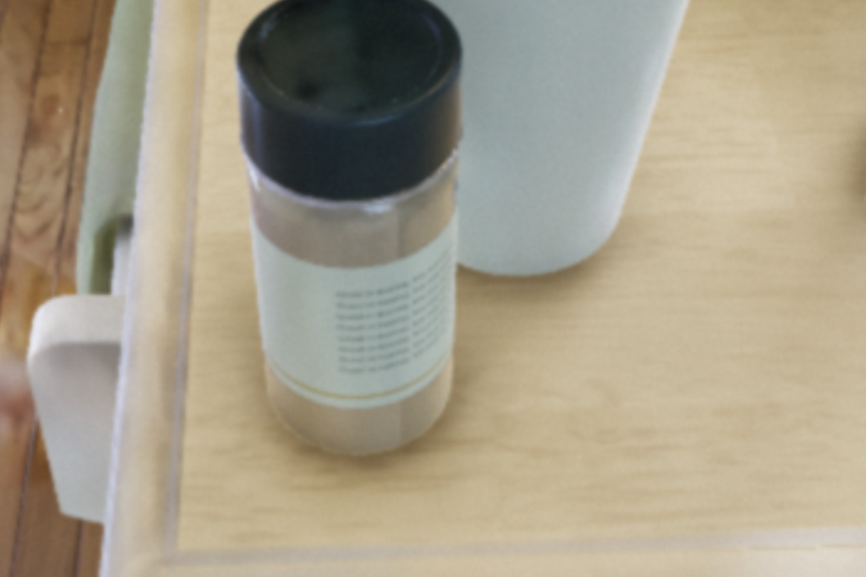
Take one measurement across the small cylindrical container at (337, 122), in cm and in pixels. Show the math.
Physical size ~ 4.3 cm
Opposite edges: (250, 219), (457, 219)
Size in the image = 457 - 250 = 207 px
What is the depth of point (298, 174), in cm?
31.0
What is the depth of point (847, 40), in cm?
46.7
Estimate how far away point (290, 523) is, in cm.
36.2
